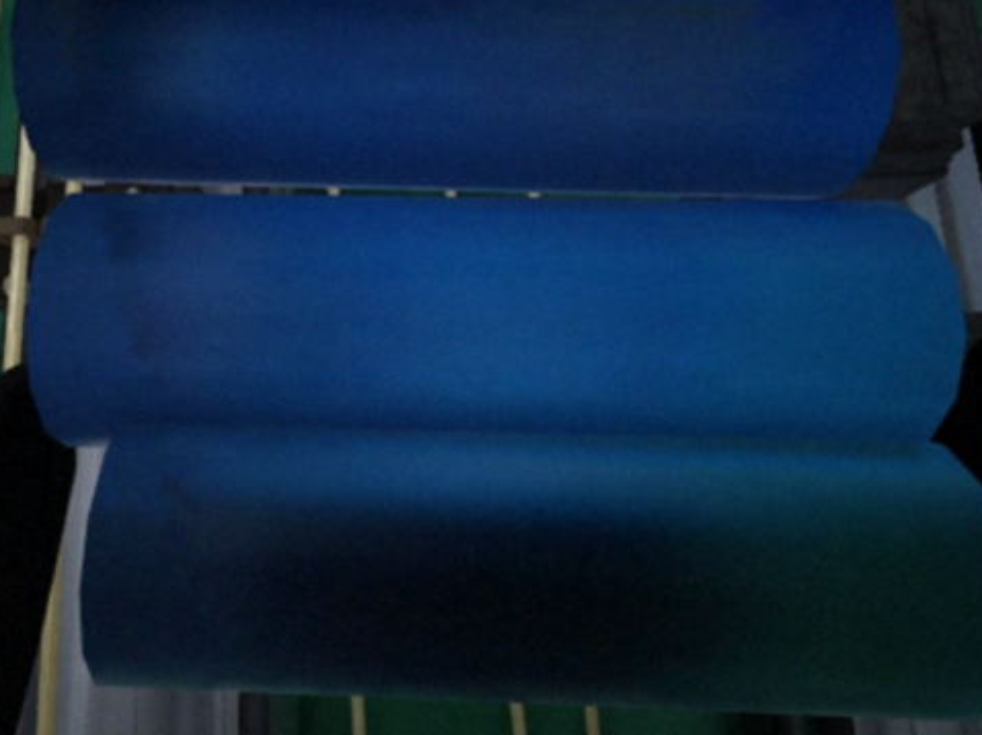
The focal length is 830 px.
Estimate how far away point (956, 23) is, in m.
0.163
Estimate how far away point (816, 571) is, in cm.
6.6
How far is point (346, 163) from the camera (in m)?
0.082
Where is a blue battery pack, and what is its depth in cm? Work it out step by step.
Position in the image: (317, 417)
Opposite edges: (39, 243), (940, 243)
Apparent span = 940 - 39 = 901 px
Actual span ≈ 7.9 cm
Depth = focal length · actual span / apparent span = 830 · 7.9 / 901 = 7.3 cm
